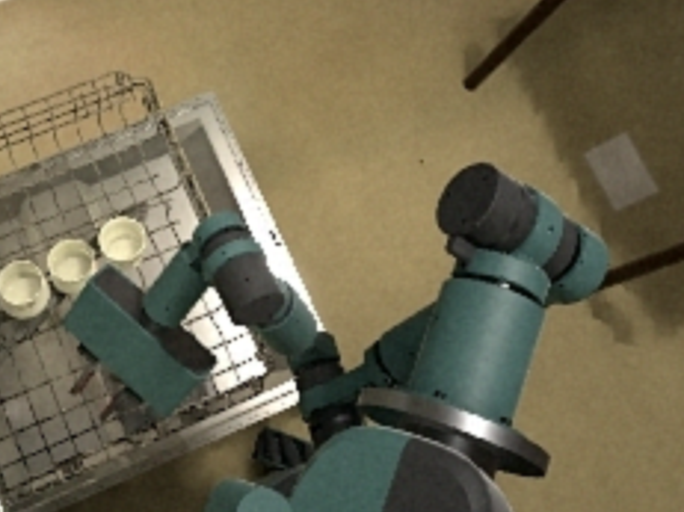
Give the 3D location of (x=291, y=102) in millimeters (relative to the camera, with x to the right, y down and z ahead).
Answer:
(-109, -323, 2187)

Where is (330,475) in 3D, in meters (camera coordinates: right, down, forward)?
(-0.012, 0.176, 0.858)

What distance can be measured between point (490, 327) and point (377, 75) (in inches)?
54.85

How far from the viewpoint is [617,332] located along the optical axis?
2.249 metres

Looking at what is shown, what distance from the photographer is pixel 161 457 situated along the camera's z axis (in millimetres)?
1823

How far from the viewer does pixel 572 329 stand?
2.229 m

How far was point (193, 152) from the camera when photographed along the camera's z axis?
194.0cm

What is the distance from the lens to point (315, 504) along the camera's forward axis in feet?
2.797

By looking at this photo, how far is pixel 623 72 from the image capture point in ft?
7.788

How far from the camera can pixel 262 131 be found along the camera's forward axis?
2159mm

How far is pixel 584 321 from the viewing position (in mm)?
2238

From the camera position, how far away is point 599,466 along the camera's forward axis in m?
2.184

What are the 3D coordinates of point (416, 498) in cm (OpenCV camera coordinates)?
(5.3, 18.5, 82.8)
